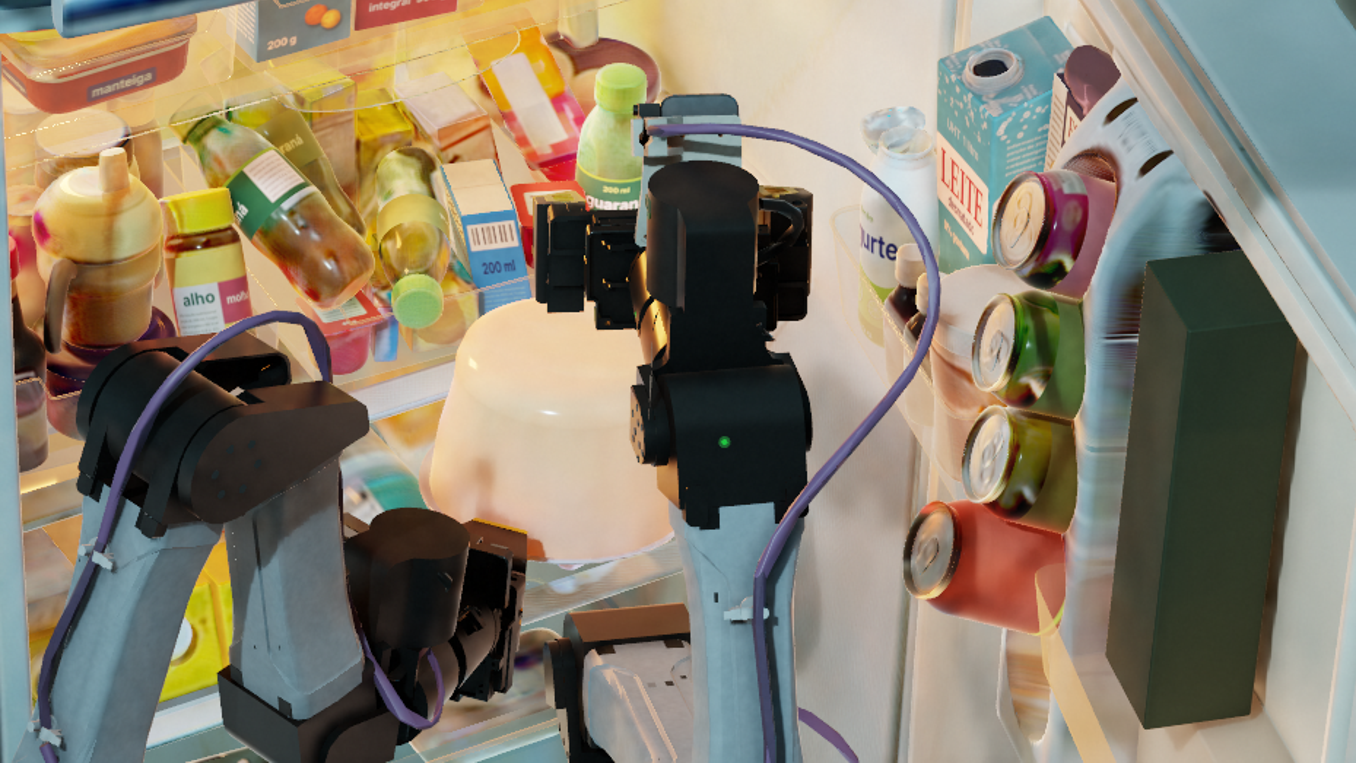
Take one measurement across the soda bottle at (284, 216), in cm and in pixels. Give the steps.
True size ≈ 14.3 cm
Opposite edges: (200, 124), (355, 294)
Apparent size = √((355 − 200)² + (294 − 124)²) = 230 px
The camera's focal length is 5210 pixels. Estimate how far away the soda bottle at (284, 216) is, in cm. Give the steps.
Distance = focal length × true size ÷ apparent size = 5210 × 14.3 ÷ 230 = 323.9 cm
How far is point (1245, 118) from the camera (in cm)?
269.7
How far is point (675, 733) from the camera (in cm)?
280.8
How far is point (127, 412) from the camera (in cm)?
269.0
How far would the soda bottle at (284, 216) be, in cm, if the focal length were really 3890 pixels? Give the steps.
Distance = focal length × true size ÷ apparent size = 3890 × 14.3 ÷ 230 = 241.9 cm
